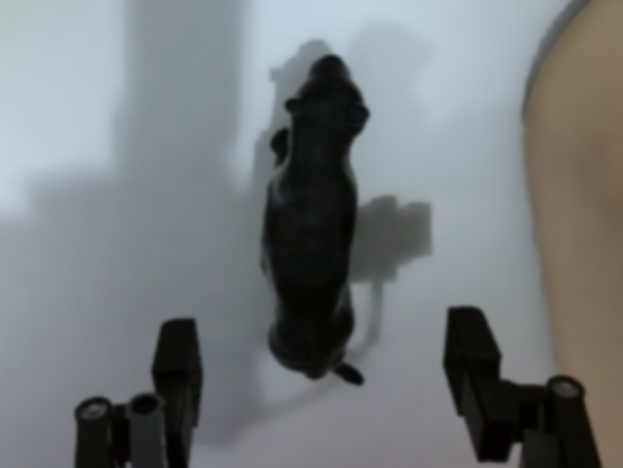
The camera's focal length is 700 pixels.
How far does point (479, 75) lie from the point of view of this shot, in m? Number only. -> 0.217
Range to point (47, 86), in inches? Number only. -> 8.3
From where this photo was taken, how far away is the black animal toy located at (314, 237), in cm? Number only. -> 18.3
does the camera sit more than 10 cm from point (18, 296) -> Yep.
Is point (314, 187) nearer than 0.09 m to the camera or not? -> Nope.
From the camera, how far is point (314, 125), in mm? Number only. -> 180
